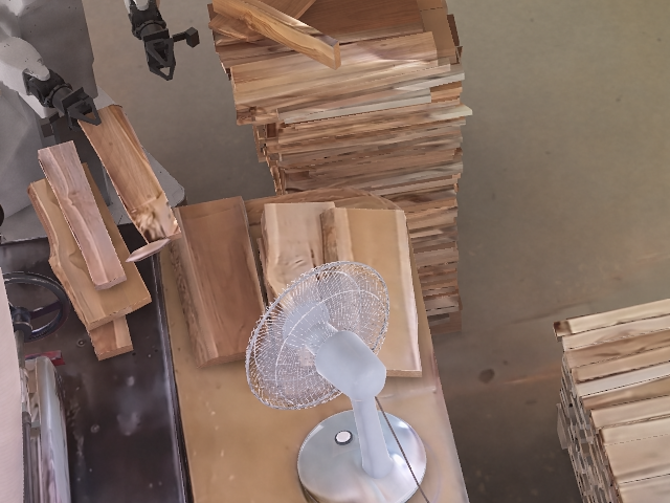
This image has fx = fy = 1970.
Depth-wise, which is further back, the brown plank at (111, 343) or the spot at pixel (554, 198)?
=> Probably the spot at pixel (554, 198).
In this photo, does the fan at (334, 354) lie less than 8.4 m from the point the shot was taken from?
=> yes
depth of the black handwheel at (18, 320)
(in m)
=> Close to 4.23 m.
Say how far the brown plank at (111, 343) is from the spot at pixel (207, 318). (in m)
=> That's roughly 0.22 m.
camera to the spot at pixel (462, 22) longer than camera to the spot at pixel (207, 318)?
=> yes
